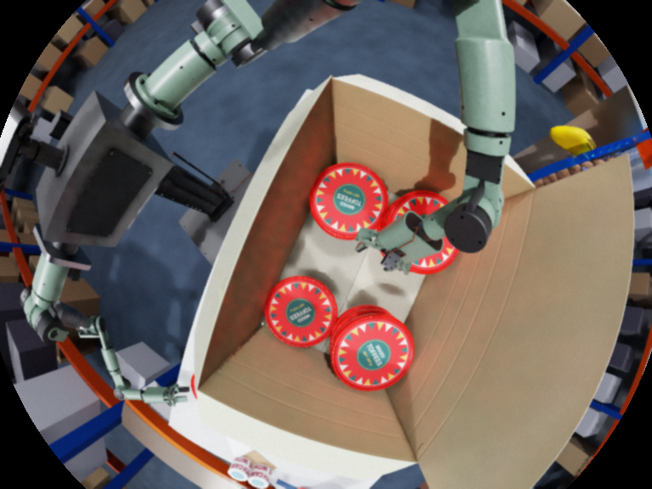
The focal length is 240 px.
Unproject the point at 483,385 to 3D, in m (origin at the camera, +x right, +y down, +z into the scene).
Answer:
(0.273, 0.245, 0.294)

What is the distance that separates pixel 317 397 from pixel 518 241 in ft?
1.88

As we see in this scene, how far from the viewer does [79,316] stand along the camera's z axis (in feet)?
1.54

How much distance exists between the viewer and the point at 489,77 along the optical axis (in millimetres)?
139

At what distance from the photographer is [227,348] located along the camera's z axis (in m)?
0.48

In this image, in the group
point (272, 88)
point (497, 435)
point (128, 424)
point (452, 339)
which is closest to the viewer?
point (497, 435)

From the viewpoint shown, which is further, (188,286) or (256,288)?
(188,286)

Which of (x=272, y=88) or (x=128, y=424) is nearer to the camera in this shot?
(x=128, y=424)

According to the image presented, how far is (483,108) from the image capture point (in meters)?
0.16

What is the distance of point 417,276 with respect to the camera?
2.664 feet

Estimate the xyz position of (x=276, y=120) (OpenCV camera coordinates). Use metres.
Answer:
(-0.395, -0.984, 1.678)

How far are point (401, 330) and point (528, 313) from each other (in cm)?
37.7

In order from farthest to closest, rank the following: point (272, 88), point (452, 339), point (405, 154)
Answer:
point (272, 88) → point (405, 154) → point (452, 339)

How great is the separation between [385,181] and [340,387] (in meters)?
0.66

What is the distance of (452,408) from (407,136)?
577mm

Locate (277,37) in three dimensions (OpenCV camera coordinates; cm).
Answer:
(-6.9, -29.0, 23.7)

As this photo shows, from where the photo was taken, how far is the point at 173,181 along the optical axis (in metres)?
0.82

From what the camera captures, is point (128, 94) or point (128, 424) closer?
point (128, 94)

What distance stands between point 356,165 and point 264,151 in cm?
120.0

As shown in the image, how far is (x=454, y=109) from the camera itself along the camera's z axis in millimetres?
1667

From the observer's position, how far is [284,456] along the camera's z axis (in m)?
0.40

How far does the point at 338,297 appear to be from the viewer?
80.7 cm

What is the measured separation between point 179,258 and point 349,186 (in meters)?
1.56
